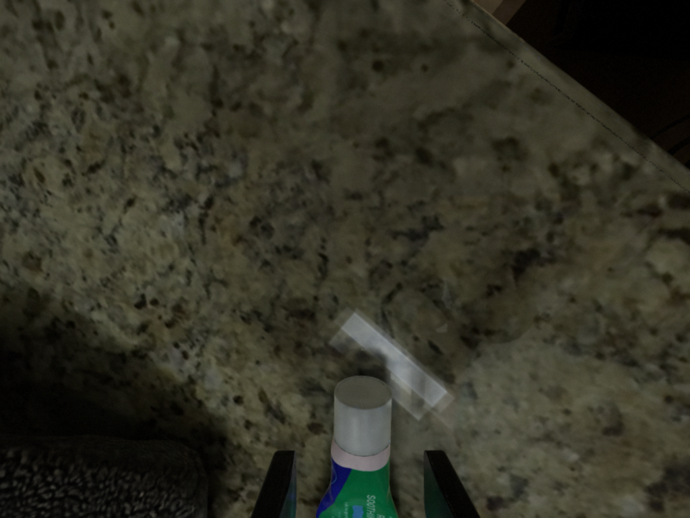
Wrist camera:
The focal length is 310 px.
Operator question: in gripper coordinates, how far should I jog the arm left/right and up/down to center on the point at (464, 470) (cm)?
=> 4.5 cm right, 1.6 cm down
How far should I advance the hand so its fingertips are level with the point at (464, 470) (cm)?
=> 2.6 cm
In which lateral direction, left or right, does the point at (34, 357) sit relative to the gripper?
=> Left
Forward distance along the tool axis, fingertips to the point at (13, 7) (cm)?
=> 3.0 cm
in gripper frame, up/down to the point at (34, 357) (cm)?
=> 2.4 cm up
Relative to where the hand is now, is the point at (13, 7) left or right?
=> Left
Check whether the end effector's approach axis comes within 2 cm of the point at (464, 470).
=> No
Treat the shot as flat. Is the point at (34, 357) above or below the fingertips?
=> Above
